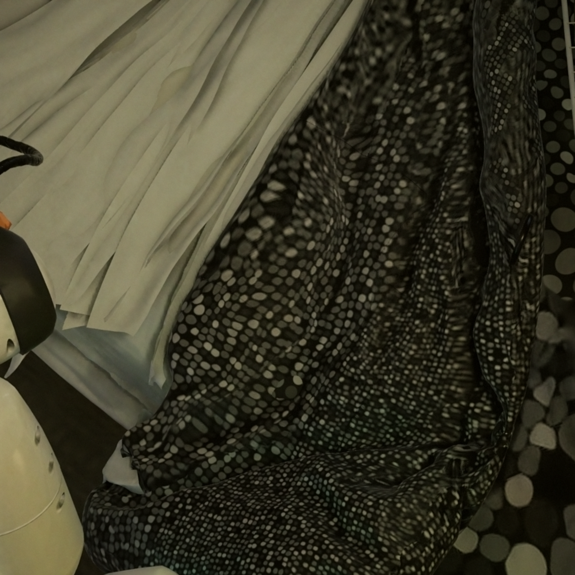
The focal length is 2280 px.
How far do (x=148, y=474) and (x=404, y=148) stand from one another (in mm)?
443

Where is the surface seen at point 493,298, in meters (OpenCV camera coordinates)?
(0.210, 0.011, 2.313)

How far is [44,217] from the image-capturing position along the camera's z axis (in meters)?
2.478

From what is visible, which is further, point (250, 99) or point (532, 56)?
point (250, 99)

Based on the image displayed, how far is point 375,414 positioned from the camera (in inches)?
93.13

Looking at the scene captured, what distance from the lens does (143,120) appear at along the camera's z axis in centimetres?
253.1

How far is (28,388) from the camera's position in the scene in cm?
318.8

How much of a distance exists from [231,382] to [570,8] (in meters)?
0.573

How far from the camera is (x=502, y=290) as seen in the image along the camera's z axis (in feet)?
7.566

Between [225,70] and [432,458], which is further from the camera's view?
[225,70]

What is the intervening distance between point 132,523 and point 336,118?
486 millimetres

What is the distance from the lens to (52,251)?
2.470 m

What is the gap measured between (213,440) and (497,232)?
380mm

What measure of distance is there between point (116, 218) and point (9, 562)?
0.721 metres

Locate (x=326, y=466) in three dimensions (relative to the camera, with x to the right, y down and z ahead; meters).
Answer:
(0.040, 0.182, 2.316)

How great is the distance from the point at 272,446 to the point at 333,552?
199 millimetres

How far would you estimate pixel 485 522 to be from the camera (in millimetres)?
2370

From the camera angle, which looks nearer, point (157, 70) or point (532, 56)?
point (532, 56)

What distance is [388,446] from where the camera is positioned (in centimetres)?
236.9

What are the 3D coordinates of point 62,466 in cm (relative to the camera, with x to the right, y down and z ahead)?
(-31.1, 24.8, 315.0)

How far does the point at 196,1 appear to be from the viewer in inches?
101.07
